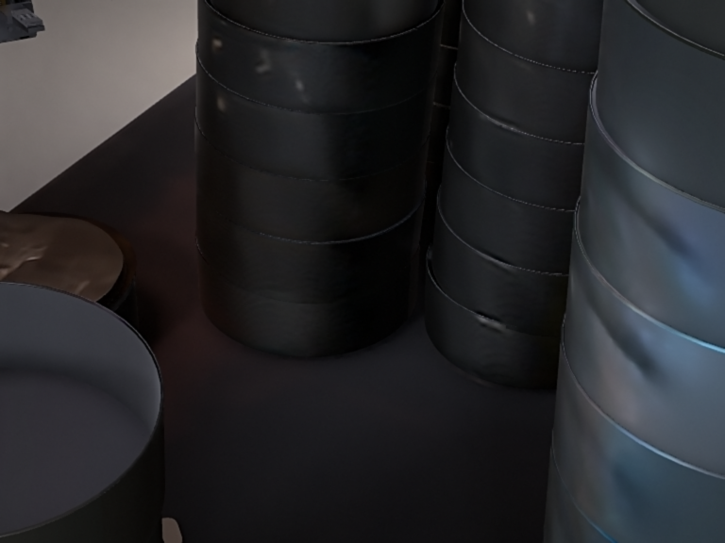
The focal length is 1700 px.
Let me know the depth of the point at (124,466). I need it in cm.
approximately 70.5 centimetres
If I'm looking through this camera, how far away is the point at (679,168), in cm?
approximately 52.0 centimetres
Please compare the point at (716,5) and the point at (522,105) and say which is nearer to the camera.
the point at (716,5)
